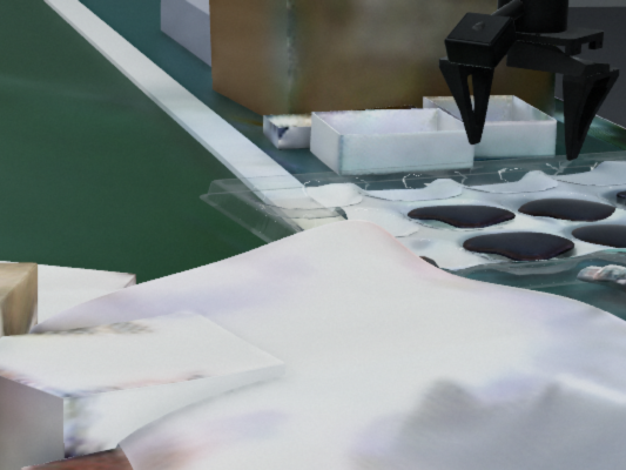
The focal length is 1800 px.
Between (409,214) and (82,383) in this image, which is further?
(409,214)

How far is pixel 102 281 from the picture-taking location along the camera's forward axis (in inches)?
42.78

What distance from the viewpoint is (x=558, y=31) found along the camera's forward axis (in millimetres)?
1430

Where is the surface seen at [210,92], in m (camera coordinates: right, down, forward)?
(-0.116, -0.162, 2.038)

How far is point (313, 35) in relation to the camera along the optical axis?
1.828 meters

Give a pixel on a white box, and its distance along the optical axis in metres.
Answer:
(168, 368), 0.866 metres

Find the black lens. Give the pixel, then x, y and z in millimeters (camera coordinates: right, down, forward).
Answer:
(580, 207), at (222, -23, 1498)

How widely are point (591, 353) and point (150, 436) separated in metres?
0.236

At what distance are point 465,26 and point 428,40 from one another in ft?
1.641

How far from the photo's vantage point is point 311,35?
1827 mm

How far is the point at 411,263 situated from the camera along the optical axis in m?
1.031

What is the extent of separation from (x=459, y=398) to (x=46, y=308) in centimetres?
27.7

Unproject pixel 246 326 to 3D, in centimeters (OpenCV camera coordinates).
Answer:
(-3.5, 4.8, 94.1)

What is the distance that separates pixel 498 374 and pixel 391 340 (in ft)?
0.204

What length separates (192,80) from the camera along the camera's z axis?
6.909 ft

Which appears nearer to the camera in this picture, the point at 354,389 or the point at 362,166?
the point at 354,389

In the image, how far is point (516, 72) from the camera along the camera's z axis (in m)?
1.925

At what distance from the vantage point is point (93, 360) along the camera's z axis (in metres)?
0.871

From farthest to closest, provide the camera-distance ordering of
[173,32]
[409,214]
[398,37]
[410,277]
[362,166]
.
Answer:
[173,32]
[398,37]
[362,166]
[409,214]
[410,277]
